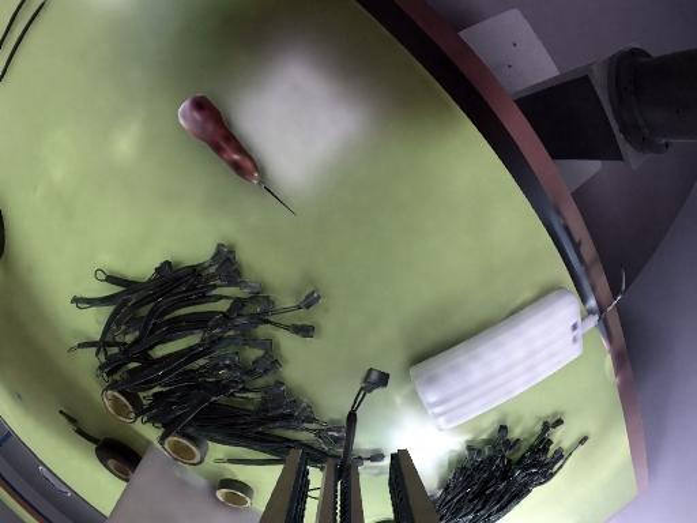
distance from camera to the cord at (373, 379), in m?
Answer:
Roughly 0.113 m from the viewpoint.
Please tell me the depth of pixel (338, 307) as seen from the camera. Answer in m.
Answer:
The depth is 0.224 m.
Distance of the white power bank at (501, 353) from the lens, in m?
Answer:
The depth is 0.206 m.
What depth would a depth sensor at the camera report for pixel (253, 179), in m?
Answer:
It's about 0.187 m away.
Could you work out the distance between the white power bank at (501, 353) and pixel (271, 279), in m?
Answer:
It comes to 0.180 m.
